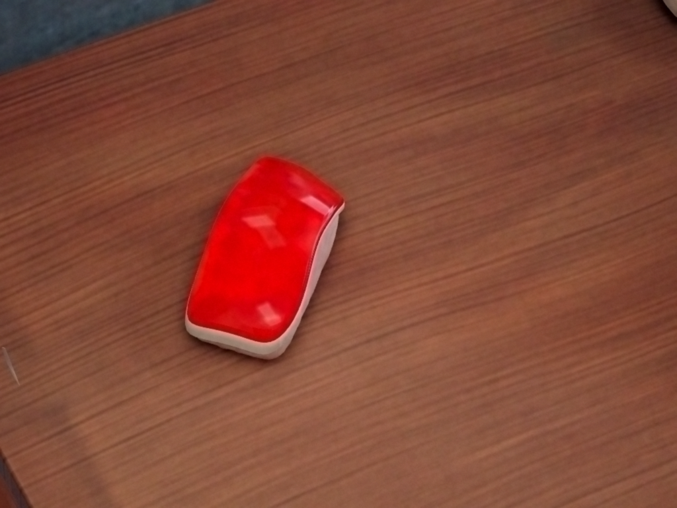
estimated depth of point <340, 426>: 57.4 centimetres.
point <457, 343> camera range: 59.5 centimetres.
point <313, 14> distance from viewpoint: 67.4 centimetres.
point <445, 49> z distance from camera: 66.8 centimetres.
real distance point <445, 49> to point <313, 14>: 4.1 centimetres.
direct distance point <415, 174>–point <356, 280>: 4.3 centimetres.
